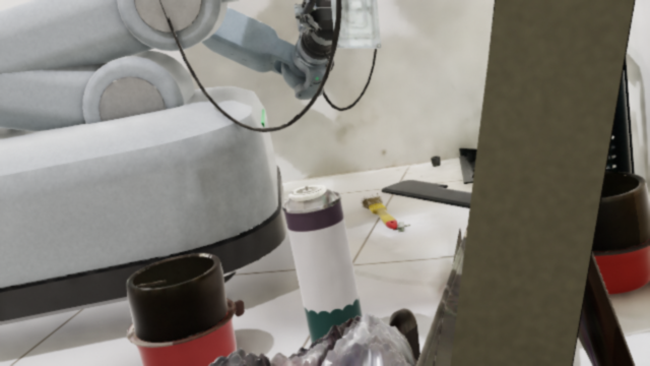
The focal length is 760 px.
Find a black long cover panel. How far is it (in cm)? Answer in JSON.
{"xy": [463, 198], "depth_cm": 135.0}
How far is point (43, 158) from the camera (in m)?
1.001
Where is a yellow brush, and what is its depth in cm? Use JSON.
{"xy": [380, 208], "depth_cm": 137.1}
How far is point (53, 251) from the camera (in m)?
1.002
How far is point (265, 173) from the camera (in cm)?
110.7
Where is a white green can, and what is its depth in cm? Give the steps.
Location: (333, 278)
Opposite edges: (295, 267), (351, 255)
Span in pixels = √((351 − 295)² + (267 − 255)²) = 57 px
Physical span ≈ 6.4 cm
Depth = focal length × physical span ÷ span in pixels = 760 × 6.4 ÷ 57 = 85.3 cm
